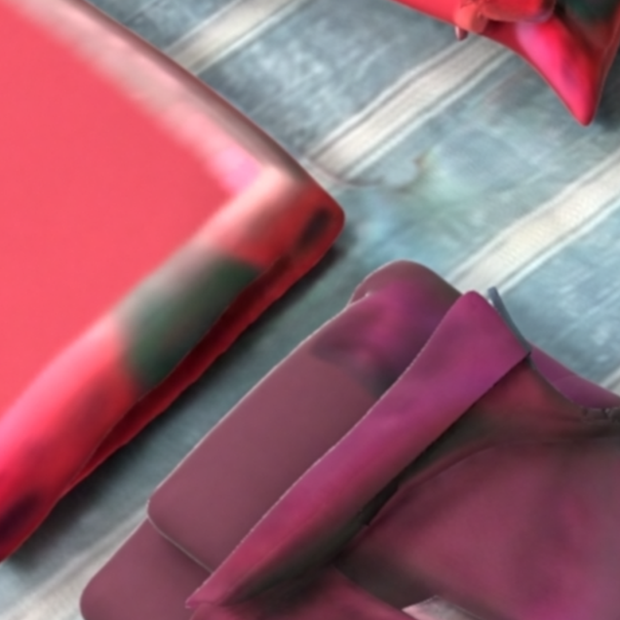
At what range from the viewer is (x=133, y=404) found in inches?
57.53

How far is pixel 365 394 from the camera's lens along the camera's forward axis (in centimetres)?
141.2

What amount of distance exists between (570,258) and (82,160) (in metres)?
0.205

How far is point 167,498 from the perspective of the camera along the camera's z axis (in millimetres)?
1389

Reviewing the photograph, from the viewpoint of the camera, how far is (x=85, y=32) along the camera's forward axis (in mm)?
1523

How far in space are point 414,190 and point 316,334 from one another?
137 mm

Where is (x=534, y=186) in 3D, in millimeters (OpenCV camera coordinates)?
(92, -51, 1565)

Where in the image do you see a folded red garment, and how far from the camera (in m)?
(78, 174), 1.487 m

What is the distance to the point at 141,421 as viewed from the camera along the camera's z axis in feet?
4.846

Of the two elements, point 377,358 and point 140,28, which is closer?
point 377,358

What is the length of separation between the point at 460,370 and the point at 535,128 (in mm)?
216

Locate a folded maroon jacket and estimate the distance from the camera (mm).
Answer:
[545,554], 1373 mm

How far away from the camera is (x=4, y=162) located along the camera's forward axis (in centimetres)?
148.7

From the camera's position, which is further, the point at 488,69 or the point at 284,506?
the point at 488,69

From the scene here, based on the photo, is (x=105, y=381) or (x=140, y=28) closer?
(x=105, y=381)

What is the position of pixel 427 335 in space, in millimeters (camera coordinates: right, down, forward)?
(44, 10, 1445)

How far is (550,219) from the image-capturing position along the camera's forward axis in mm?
1556

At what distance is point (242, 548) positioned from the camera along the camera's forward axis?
4.423 ft

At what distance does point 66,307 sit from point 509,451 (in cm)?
18.1
